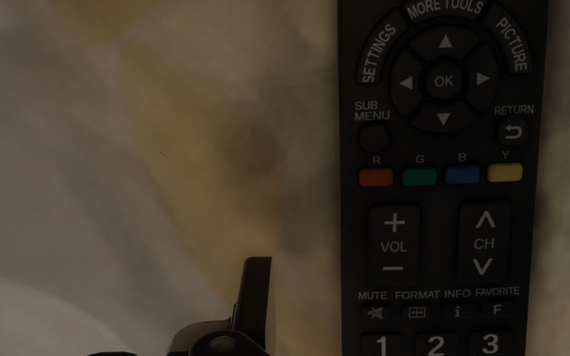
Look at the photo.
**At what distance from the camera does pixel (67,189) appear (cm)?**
18.5

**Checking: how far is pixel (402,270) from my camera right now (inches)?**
6.4

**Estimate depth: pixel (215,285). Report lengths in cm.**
19.6

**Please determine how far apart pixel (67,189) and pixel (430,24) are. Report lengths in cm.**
11.1

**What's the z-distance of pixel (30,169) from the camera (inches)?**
7.2

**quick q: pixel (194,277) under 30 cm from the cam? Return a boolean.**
True

